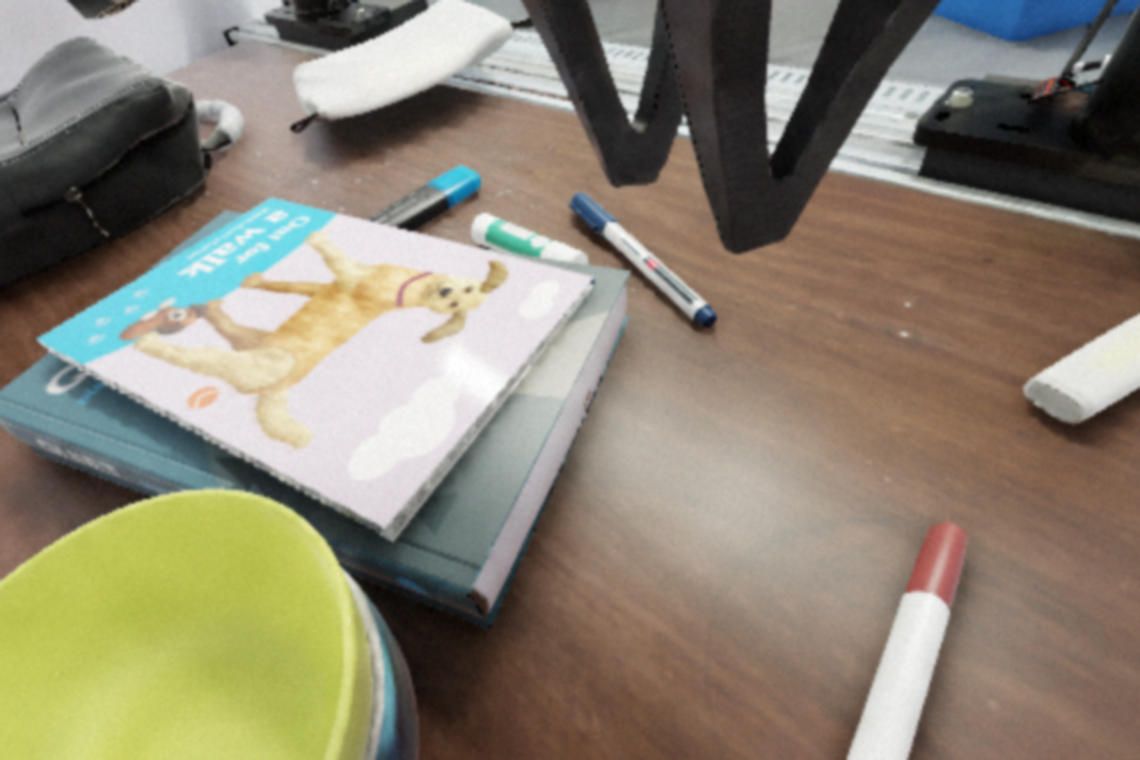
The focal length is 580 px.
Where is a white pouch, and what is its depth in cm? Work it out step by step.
Pixel: (344, 88)
Edge pixels: (302, 105), (496, 15)
Apparent size = sqrt((496 - 302)^2 + (105 - 15)^2) = 214 px
Real size ≈ 18.6 cm
Depth = focal length * real size / apparent size = 580 * 18.6 / 214 = 50.4 cm
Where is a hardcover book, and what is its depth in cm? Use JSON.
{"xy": [497, 497], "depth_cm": 20.4}
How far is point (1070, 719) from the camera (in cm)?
16.7
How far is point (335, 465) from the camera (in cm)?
20.9
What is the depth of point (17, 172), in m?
0.378
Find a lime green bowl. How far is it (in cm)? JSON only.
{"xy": [159, 678], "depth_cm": 17.3}
